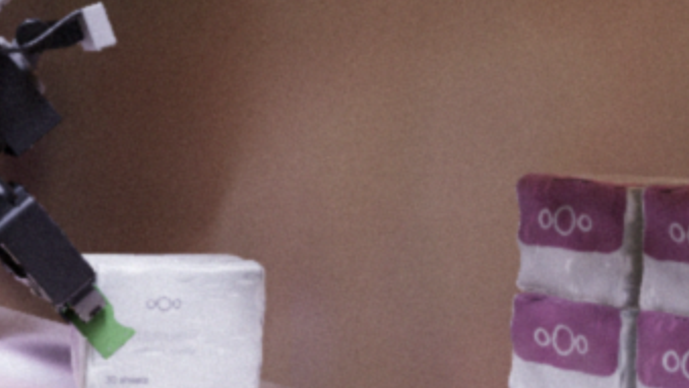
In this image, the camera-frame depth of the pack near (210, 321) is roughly 33 inches.
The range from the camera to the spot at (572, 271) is 28 inches.
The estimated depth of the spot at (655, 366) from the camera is 26 inches.
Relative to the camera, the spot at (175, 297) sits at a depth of 32 inches.
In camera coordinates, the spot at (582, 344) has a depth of 28 inches.
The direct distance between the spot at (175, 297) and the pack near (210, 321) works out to 1 inch.
